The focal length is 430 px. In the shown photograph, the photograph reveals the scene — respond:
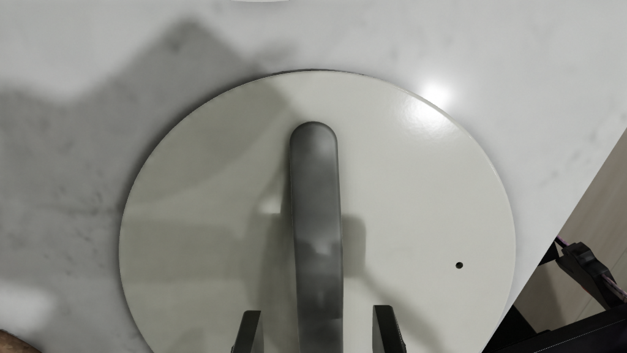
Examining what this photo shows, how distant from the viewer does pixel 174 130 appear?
0.198m

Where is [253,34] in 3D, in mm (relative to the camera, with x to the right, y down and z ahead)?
(-27, -63, 193)

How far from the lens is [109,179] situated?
0.212 m

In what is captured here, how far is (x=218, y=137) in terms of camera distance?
199 millimetres

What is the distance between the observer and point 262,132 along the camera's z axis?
19.9cm

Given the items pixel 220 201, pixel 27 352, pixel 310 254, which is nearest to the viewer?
pixel 310 254

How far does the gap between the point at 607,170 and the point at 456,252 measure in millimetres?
1246

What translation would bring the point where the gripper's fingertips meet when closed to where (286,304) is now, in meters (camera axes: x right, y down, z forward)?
(-0.016, 0.007, 0.050)

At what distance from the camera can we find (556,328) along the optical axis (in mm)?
1364

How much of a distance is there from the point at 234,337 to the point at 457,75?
6.85 inches

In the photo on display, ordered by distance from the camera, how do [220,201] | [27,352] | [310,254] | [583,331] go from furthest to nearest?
[583,331] > [27,352] > [220,201] > [310,254]

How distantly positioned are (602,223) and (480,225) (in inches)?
51.03

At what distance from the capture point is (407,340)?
23.3 cm

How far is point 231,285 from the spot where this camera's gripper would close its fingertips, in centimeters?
6.3

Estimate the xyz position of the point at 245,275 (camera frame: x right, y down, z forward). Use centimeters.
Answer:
(-3.5, 5.0, 22.0)

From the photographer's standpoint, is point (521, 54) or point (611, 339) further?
point (611, 339)

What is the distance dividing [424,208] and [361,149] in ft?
0.141

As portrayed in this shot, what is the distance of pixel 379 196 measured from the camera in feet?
0.684

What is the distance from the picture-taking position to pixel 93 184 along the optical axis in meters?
0.213

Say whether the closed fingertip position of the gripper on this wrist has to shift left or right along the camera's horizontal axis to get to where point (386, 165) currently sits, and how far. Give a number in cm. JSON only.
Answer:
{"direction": "right", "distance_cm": 3.3}

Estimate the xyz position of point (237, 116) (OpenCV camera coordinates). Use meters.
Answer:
(-0.035, -0.027, 0.196)

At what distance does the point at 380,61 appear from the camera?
197mm

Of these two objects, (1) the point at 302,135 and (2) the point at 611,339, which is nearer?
(1) the point at 302,135

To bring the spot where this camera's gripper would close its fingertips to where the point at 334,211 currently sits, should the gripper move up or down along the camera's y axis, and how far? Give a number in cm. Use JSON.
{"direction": "up", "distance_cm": 4.5}

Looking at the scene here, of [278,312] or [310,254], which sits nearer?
[310,254]

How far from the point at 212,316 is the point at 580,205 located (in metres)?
1.304

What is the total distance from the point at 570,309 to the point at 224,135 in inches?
58.35
